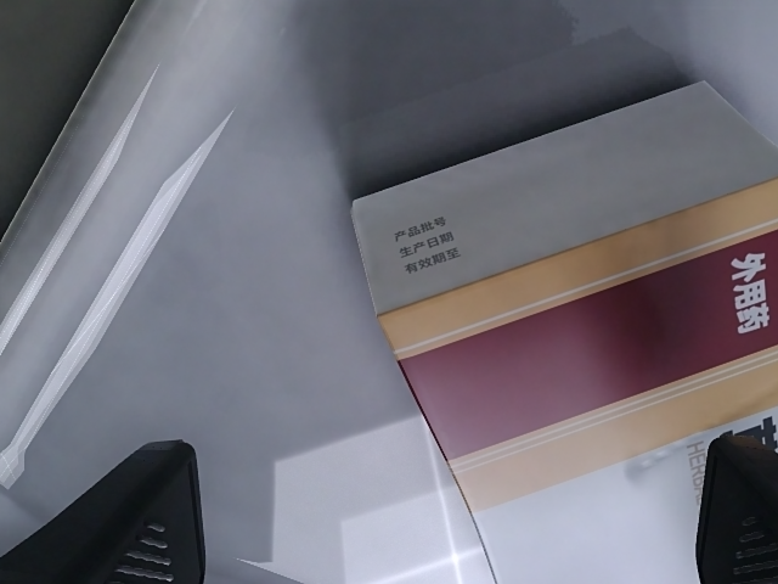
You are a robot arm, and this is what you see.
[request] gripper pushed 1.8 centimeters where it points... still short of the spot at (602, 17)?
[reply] yes
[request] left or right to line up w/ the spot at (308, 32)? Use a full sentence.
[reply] To reach the spot at (308, 32), the hand has to go left.
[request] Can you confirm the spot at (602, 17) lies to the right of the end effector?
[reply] yes
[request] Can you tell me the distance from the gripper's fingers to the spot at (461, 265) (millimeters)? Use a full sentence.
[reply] The straight-line distance between the gripper tips and the spot at (461, 265) is 33 millimeters.
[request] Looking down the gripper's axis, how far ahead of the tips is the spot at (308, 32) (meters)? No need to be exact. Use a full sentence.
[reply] The spot at (308, 32) lies ahead of the gripper tips, along the gripper axis, by 0.03 meters.
